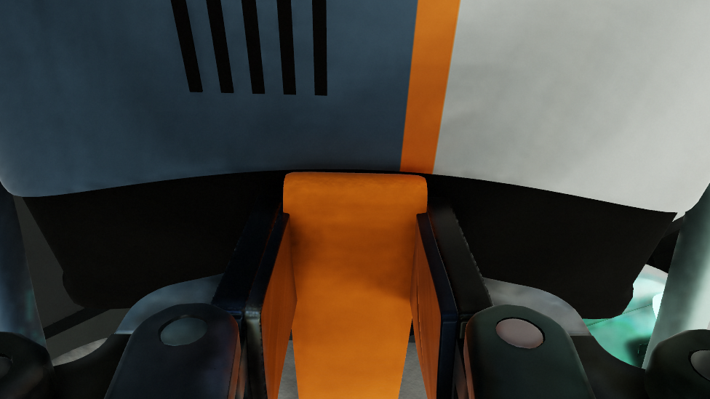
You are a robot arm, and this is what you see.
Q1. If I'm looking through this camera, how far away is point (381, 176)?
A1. about 3.7 inches

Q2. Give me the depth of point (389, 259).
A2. about 3.8 inches

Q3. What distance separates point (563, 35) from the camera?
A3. about 3.1 inches

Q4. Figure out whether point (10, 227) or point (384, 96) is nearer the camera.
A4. point (384, 96)

